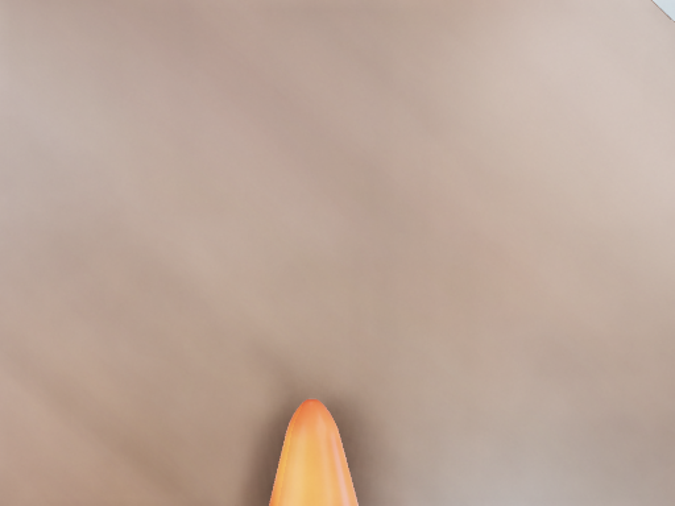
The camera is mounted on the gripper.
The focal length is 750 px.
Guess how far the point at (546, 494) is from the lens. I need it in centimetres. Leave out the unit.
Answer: 16.8
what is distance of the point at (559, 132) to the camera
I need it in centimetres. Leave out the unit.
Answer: 16.7
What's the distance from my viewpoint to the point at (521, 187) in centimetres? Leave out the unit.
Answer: 16.7
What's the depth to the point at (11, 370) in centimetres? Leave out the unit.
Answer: 16.4
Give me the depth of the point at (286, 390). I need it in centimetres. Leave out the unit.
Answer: 16.6
